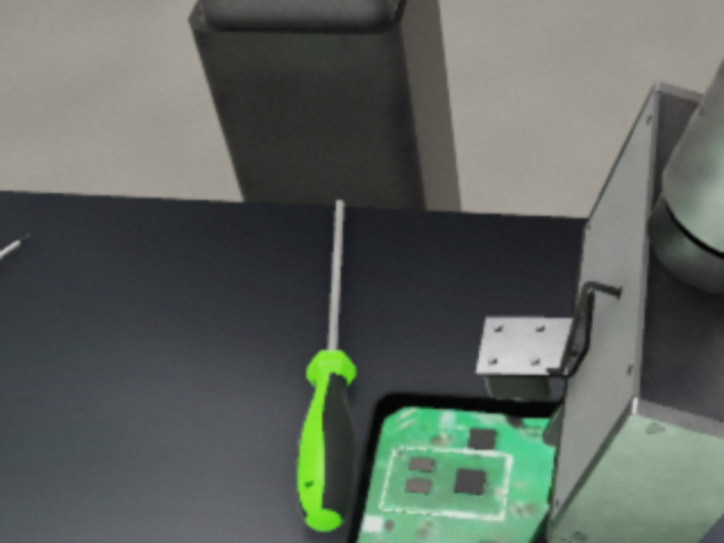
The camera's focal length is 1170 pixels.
### i need the depth for the screwdriver at (314, 487)
roughly 541 mm

### In terms of distance to the camera, which is greater: the spot at pixel (598, 378) or the spot at pixel (443, 135)?
the spot at pixel (443, 135)

### The screwdriver at (314, 487) and the spot at pixel (241, 164): distance?
roughly 461 mm

### Give me the range from the camera to the spot at pixel (595, 530).
roughly 375 mm

### Which is closest to the camera between the spot at pixel (636, 289) and the spot at pixel (400, 205)?
the spot at pixel (636, 289)

